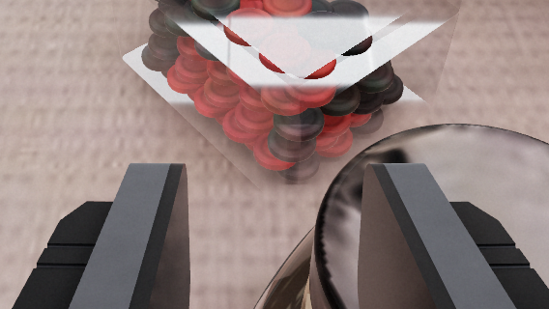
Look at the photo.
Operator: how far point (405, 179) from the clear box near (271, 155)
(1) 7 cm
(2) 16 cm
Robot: (2)
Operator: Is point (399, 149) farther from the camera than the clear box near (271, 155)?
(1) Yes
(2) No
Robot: (2)
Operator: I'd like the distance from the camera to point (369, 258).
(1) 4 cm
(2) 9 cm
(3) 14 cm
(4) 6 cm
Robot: (2)
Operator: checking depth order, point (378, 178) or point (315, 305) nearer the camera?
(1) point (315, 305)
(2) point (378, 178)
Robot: (2)
